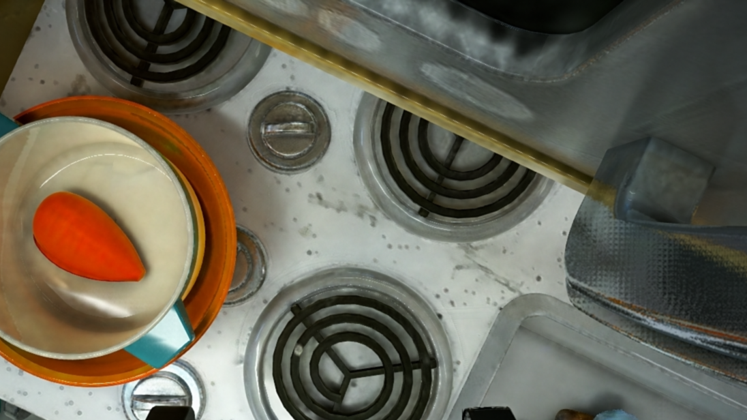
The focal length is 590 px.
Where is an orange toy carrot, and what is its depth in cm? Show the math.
Position in the image: (80, 243)
Edges: (37, 207), (139, 280)
Size in pixels = sqrt((139 - 37)**2 + (280 - 207)**2) = 125 px
True size ~ 6.9 cm
Distance from the camera = focal length * true size / size in pixels = 590 * 6.9 / 125 = 32.6 cm
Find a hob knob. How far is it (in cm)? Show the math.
Position in the image: (285, 121)
Edges: (289, 101), (289, 160)
Size in pixels = 160 - 101 = 59 px
True size ~ 3.6 cm
Distance from the camera = focal length * true size / size in pixels = 590 * 3.6 / 59 = 36.0 cm
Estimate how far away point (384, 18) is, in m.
0.106
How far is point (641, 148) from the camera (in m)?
0.102
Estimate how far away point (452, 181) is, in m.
0.378
